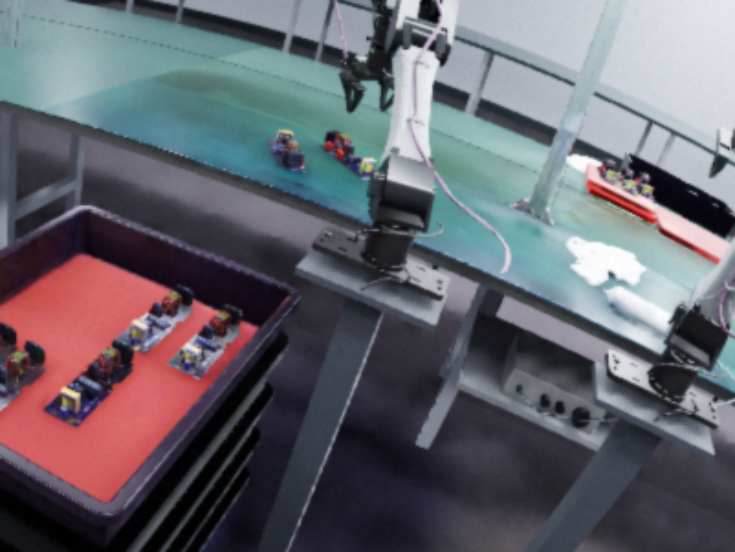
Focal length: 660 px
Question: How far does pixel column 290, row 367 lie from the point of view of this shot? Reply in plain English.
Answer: Depth: 1.97 meters.

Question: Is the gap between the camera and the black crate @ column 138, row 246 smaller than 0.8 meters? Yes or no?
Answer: No

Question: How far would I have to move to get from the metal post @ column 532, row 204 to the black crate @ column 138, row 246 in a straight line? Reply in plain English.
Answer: About 0.86 meters apart.

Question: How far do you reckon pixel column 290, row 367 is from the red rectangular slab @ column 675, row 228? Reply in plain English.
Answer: roughly 1.25 meters

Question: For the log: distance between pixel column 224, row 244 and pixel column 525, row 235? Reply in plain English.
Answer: 1.44 meters or so.

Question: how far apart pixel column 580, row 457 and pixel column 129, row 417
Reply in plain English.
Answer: I'd say 1.60 meters.

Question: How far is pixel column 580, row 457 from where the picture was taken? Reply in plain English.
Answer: Depth: 2.04 meters.

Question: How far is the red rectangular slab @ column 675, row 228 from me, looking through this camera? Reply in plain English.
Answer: Its depth is about 1.85 meters.

